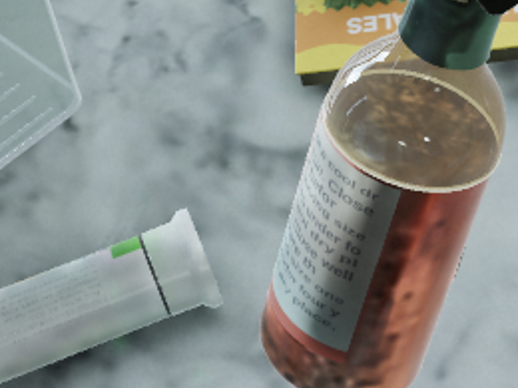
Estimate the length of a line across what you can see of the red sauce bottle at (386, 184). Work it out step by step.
Real span ~ 4.9 cm
Edges: (307, 154), (475, 218)
Span in the image = sqrt((475 - 307)**2 + (218 - 154)**2) = 180 px
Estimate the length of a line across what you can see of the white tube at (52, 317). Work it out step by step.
Real span ~ 2.8 cm
Edges: (35, 274), (68, 355)
Span in the image = sqrt((68 - 35)**2 + (355 - 274)**2) = 87 px
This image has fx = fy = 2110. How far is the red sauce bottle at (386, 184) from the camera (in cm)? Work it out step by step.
Depth = focal length * real span / span in the image = 2110 * 4.9 / 180 = 57.4 cm
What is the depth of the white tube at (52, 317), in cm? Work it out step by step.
Depth = focal length * real span / span in the image = 2110 * 2.8 / 87 = 67.9 cm
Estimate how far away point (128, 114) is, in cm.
77.2
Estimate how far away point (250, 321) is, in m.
0.697
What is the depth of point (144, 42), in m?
0.798
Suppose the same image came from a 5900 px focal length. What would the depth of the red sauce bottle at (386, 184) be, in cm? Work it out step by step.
Depth = focal length * real span / span in the image = 5900 * 4.9 / 180 = 160.6 cm
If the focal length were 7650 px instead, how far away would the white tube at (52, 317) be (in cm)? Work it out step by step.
Depth = focal length * real span / span in the image = 7650 * 2.8 / 87 = 246.2 cm
